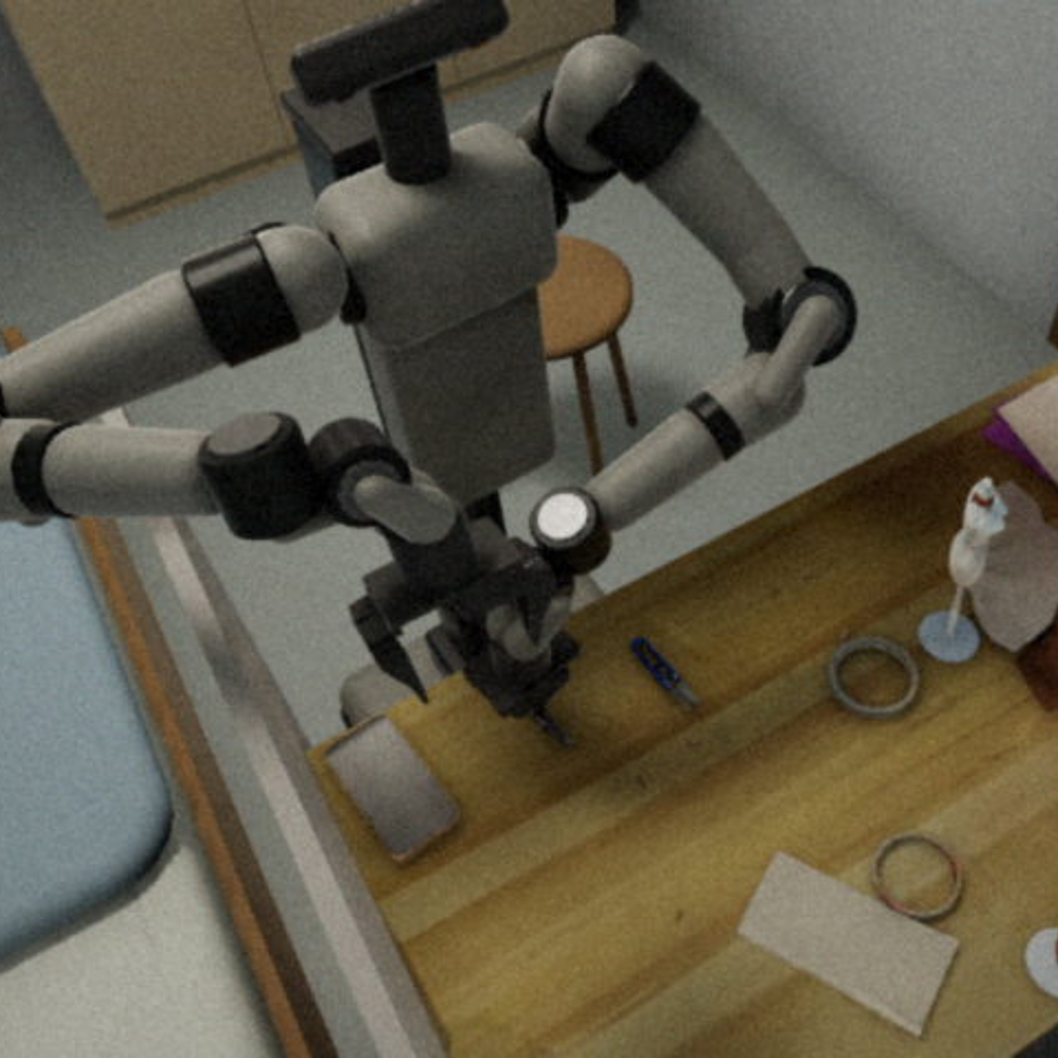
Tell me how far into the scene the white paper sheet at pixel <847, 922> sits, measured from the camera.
~107.6 centimeters
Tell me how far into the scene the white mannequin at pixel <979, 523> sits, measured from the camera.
~104.9 centimeters
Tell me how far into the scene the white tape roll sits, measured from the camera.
~119.9 centimeters
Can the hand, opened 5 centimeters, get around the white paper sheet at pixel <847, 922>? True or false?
False
